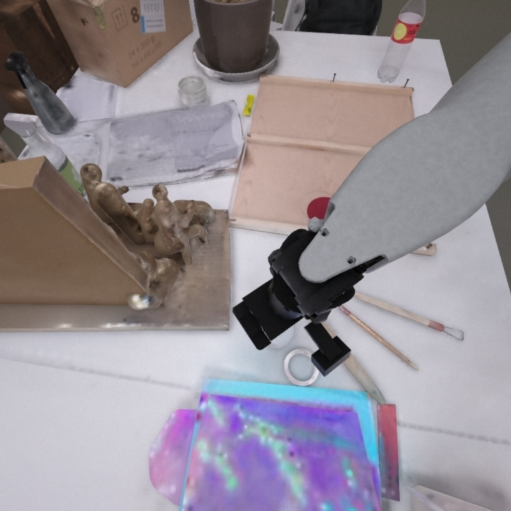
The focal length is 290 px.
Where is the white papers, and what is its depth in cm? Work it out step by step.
Pixel: (140, 142)
Endpoints: (108, 156), (243, 135)
Size in pixels = √((243 − 108)² + (156 − 135)²) = 137 px
True size ≈ 36.5 cm
Distance from the camera = focal length × true size ÷ size in pixels = 290 × 36.5 ÷ 137 = 77.3 cm
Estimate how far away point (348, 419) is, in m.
0.49
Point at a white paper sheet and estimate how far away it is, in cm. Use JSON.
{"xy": [92, 95], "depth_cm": 91.0}
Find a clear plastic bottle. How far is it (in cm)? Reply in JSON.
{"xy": [404, 37], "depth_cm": 79.5}
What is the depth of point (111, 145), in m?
0.79
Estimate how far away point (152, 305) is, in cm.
54.5
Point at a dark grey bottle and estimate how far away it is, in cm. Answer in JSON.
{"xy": [62, 124], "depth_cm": 81.5}
